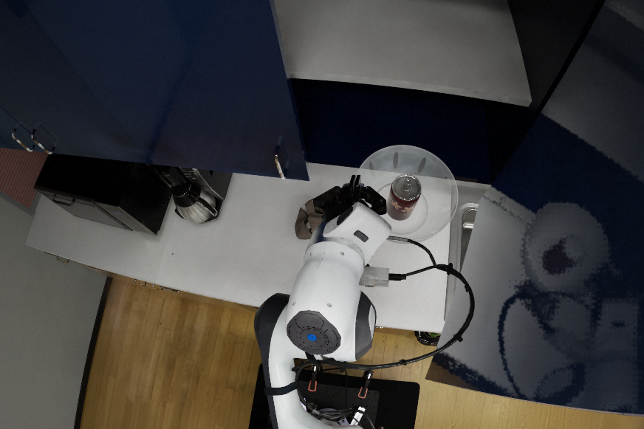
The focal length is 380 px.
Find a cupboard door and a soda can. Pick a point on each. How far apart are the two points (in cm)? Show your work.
Cupboard door: pixel (4, 38), depth: about 53.3 cm
Soda can: pixel (406, 184), depth: about 67.3 cm
Offset across the image: about 84.3 cm
Depth offset = 67.3 - 53.3 = 14.0 cm
Distance = sqrt(offset across the image^2 + depth offset^2) = sqrt(84.3^2 + 14.0^2) = 85.5 cm
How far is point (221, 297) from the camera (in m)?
1.371
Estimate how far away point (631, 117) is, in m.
0.236
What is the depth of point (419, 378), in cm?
192.9
